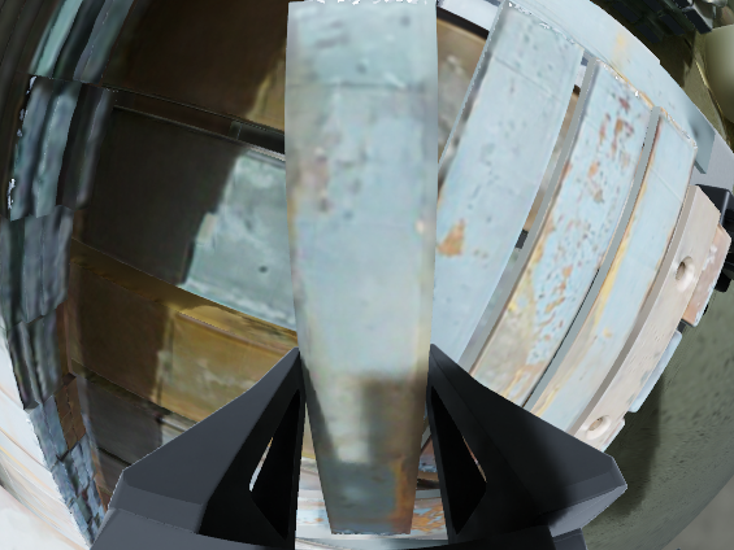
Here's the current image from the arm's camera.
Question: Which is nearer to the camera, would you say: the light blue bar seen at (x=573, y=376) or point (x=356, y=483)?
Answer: Point (x=356, y=483).

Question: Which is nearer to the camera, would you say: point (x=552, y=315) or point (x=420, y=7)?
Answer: Point (x=420, y=7).

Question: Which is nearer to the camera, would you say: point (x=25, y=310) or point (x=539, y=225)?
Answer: Point (x=25, y=310).

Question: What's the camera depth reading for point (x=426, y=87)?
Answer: 8.1 cm.

